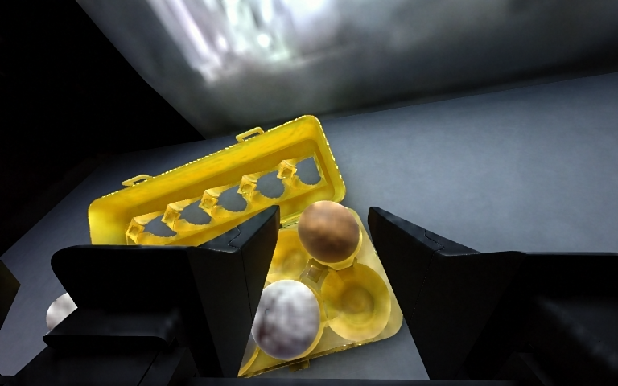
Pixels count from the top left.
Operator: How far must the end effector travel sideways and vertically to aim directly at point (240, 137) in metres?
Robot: left 0.075 m; up 0.033 m
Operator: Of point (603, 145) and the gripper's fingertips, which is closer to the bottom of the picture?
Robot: the gripper's fingertips
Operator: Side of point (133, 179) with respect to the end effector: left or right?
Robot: left
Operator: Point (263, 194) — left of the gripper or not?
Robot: yes
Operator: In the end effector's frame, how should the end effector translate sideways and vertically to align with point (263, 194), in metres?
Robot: left 0.067 m; down 0.041 m
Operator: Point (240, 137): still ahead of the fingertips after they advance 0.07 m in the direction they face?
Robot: yes
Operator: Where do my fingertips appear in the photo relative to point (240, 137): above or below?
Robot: below
